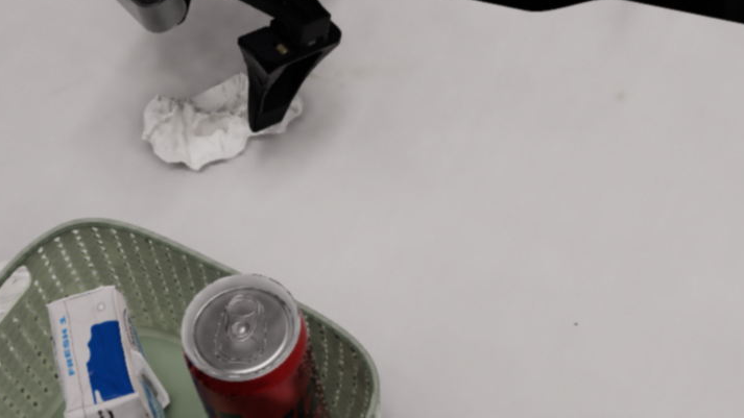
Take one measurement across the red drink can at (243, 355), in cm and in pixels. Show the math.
Real size ~ 5.6 cm
Edges: (189, 371), (309, 338)
Size in pixels = sqrt((309 - 189)**2 + (371 - 338)**2) = 124 px
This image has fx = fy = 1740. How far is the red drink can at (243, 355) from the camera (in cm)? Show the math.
Distance = focal length * real size / size in pixels = 1740 * 5.6 / 124 = 78.6 cm
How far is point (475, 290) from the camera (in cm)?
95.1
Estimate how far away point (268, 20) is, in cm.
109.0
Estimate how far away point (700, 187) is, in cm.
97.2
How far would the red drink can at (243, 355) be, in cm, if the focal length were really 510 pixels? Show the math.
Distance = focal length * real size / size in pixels = 510 * 5.6 / 124 = 23.0 cm
